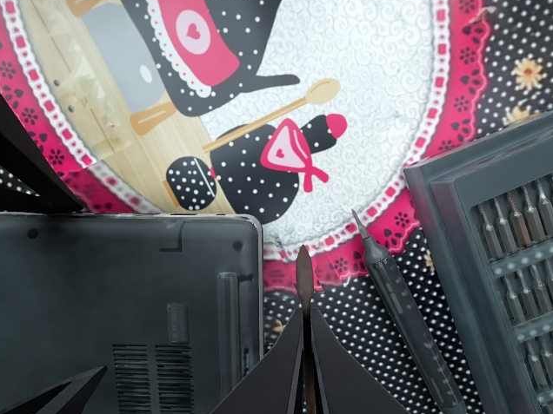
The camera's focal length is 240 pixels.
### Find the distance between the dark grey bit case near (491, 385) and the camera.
0.123 m

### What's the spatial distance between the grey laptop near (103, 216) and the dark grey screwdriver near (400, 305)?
0.178 m

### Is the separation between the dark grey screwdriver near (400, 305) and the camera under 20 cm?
yes

